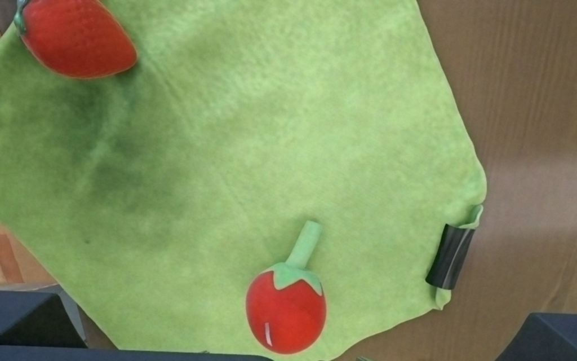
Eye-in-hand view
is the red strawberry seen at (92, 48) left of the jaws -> yes
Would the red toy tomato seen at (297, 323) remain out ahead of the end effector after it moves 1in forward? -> no
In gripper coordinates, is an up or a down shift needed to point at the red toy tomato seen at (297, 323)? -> up
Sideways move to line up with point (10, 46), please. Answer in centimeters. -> 14.5cm left
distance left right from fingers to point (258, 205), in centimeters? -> 1.7cm left
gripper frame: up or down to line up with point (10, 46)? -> up
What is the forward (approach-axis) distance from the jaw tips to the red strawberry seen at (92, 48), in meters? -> 0.030m
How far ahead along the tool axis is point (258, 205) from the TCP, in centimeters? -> 6.2cm
